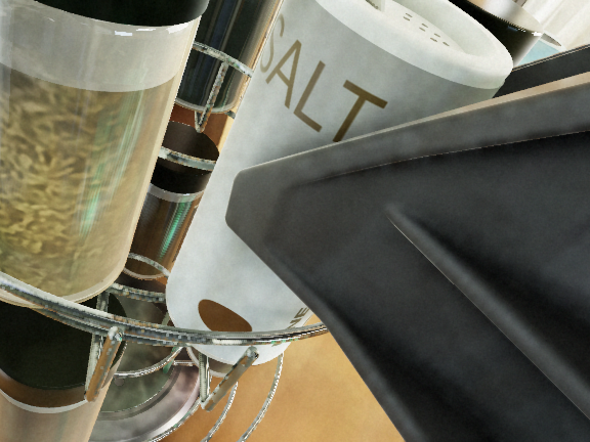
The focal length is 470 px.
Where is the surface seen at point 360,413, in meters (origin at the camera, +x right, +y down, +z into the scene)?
(0.042, 0.126, 0.310)

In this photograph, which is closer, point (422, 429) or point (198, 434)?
point (422, 429)

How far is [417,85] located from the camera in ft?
0.23

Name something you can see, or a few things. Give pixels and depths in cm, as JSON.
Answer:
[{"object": "wire spice rack", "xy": [157, 392], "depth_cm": 25.1}]

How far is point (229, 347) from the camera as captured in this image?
119 mm

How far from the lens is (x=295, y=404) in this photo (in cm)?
29.4

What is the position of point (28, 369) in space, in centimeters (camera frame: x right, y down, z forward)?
(-8.1, 4.5, 13.7)

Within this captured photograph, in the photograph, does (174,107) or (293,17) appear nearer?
(293,17)

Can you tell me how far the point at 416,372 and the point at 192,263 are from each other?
61 millimetres

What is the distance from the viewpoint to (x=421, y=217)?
0.204ft

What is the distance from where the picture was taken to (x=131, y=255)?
257mm

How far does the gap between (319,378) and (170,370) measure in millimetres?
103

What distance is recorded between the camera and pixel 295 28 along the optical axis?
0.07m

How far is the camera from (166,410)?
0.25 meters

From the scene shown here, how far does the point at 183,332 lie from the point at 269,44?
2.24 inches

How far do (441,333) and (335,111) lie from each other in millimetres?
37

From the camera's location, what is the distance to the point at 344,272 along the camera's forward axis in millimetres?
74
